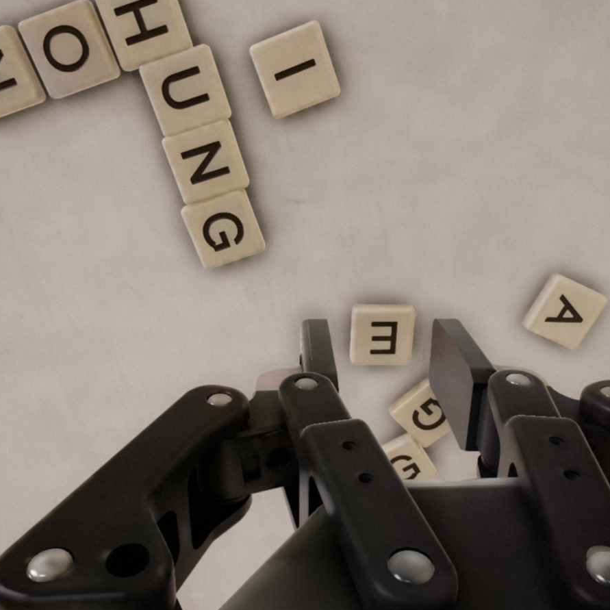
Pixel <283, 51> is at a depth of 6.1 inches.
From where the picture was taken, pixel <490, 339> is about 7.6 inches away.
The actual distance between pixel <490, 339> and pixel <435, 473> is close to 2.0 inches.
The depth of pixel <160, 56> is 6.1 inches.
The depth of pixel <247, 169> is 6.7 inches.
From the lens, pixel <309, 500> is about 4.1 inches away.
